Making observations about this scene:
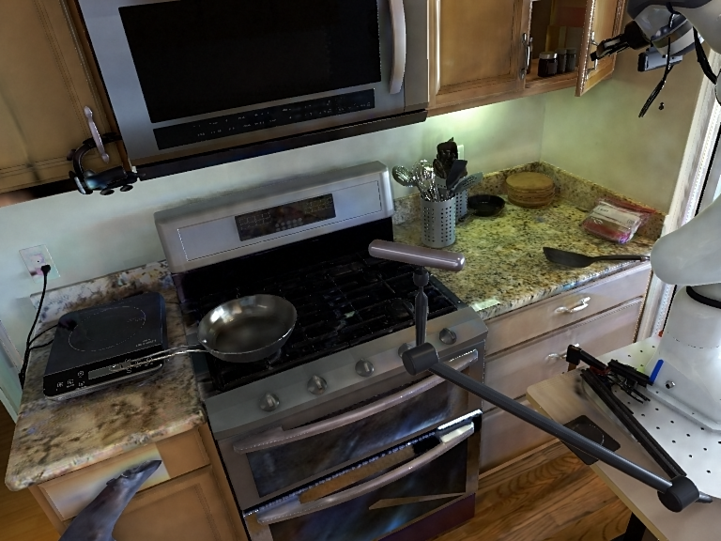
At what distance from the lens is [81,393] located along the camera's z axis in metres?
1.27

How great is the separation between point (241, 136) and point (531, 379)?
122.1 centimetres

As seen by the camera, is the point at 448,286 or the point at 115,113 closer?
the point at 115,113

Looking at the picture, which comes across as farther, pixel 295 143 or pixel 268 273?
pixel 268 273

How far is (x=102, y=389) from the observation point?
1311 mm

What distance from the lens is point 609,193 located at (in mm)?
1822

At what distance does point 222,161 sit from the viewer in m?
1.23

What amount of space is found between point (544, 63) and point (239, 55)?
3.295 feet

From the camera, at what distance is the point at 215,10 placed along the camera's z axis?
3.476 ft

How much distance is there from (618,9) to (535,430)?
1.43m

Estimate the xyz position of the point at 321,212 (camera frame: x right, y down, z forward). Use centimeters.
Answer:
(-12.7, -18.8, 165.9)

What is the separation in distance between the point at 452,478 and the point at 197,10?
151.8 centimetres

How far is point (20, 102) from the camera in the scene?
107.3cm

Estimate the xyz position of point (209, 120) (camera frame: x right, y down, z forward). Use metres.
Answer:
(-0.342, -0.340, 1.155)

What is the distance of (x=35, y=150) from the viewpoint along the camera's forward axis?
112.2cm

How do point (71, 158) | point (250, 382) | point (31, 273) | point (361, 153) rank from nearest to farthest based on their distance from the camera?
1. point (71, 158)
2. point (250, 382)
3. point (31, 273)
4. point (361, 153)

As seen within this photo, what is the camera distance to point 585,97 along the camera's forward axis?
1.83m
